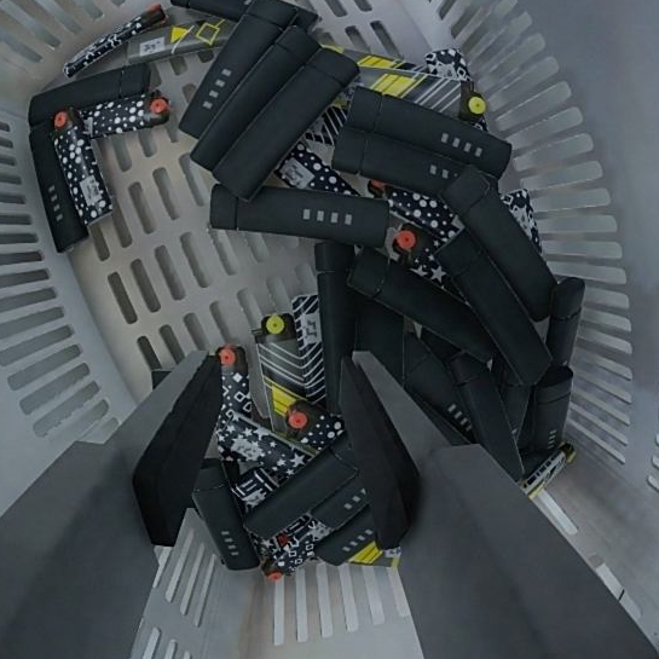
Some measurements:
* **end effector to the dark grey cylinder near column 368, row 154 axial:** 0.075 m
* **jaws-to-surface at column 497, row 426 translation:** 0.106 m to the right; 0.053 m down; 0.056 m forward
* **remaining TCP advance to the surface at column 489, row 347:** 0.063 m
* **the dark grey cylinder near column 368, row 154 lateral displacement from the jaws:** 0.037 m to the right
* **wrist cam up-down from the gripper axis to the dark grey cylinder near column 368, row 154:** 0.070 m up
* **fingertip move to the surface at column 602, row 207:** 0.130 m to the right; 0.056 m up; 0.030 m forward
* **the surface at column 489, row 347 L-R distance from jaws:** 0.096 m to the right
